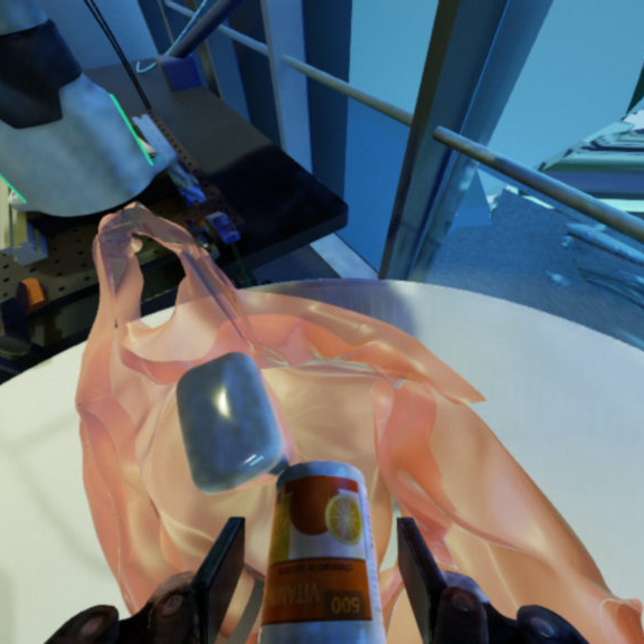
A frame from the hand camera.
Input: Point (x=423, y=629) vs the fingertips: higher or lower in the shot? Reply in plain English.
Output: In the shot, point (x=423, y=629) appears lower than the fingertips.
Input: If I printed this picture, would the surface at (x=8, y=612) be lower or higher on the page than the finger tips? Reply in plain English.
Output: The surface at (x=8, y=612) is lower in the picture.
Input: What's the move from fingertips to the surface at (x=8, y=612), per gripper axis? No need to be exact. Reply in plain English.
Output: 0.19 metres to the left, 0.07 metres down and 0.04 metres forward, gripper frame.
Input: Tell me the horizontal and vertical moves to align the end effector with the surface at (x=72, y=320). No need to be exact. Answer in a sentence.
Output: Jog 0.27 metres to the left and 0.12 metres up.
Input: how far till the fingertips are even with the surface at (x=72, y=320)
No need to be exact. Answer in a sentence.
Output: That'd be 0.14 metres.
